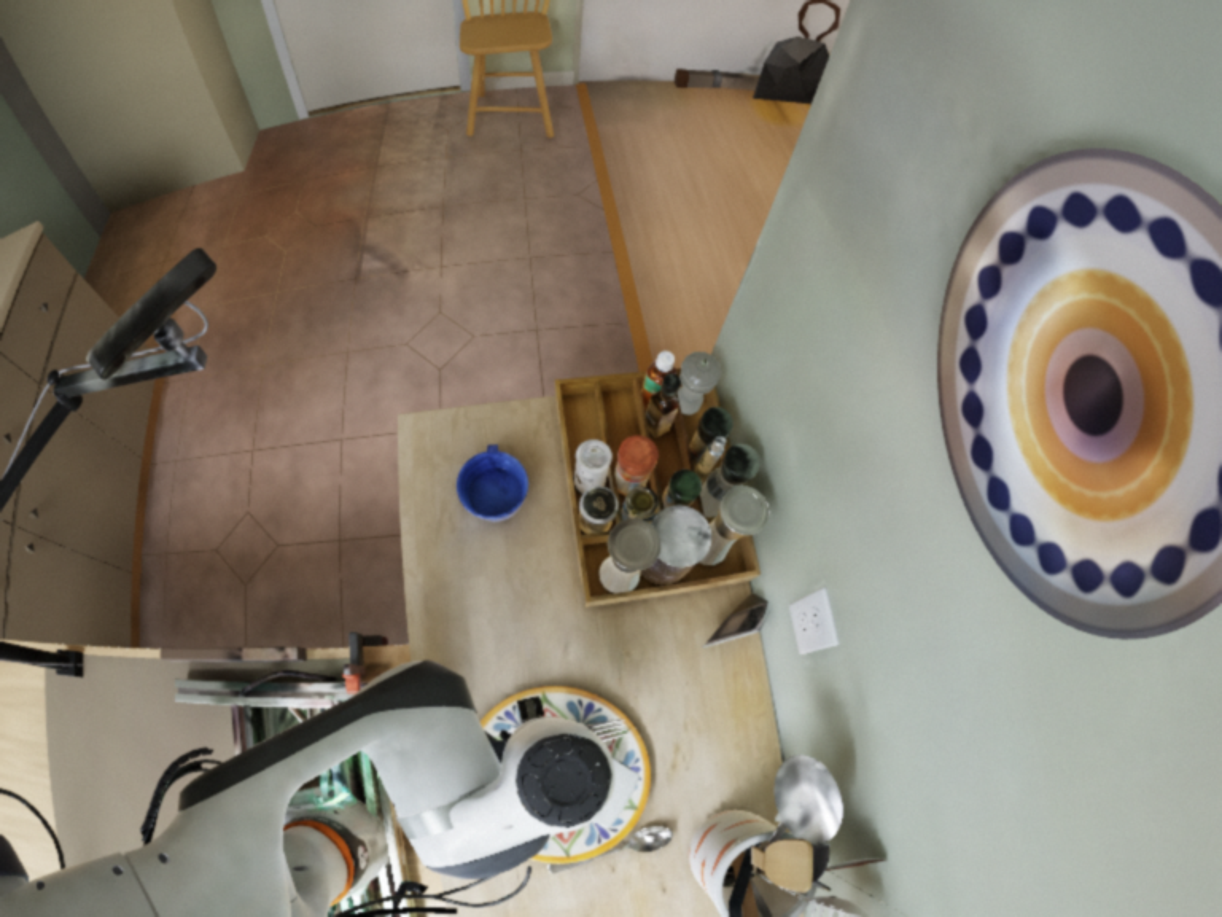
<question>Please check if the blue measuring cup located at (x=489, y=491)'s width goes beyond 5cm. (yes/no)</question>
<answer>Yes</answer>
